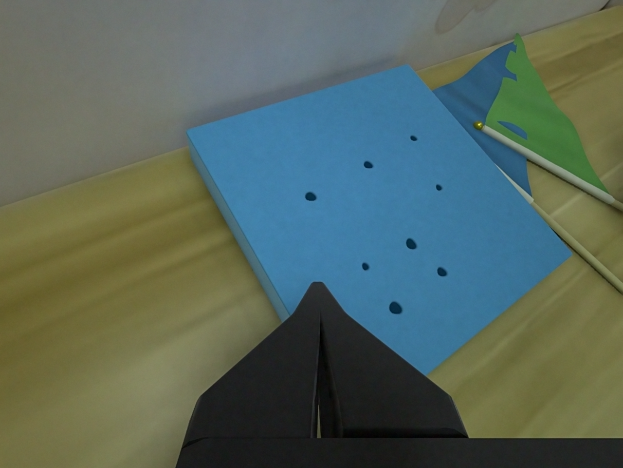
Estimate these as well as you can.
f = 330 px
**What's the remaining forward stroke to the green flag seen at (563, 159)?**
The green flag seen at (563, 159): 20.5 centimetres.

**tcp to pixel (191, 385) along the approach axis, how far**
That'd be 1.1 centimetres.

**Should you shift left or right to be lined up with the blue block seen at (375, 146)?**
Pretty sure it's right.

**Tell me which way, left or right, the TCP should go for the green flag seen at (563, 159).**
right

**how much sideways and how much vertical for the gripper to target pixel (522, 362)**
That's 13.8 centimetres to the right and 9.6 centimetres down.

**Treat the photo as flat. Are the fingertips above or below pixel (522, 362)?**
The fingertips appear above pixel (522, 362) in the photo.

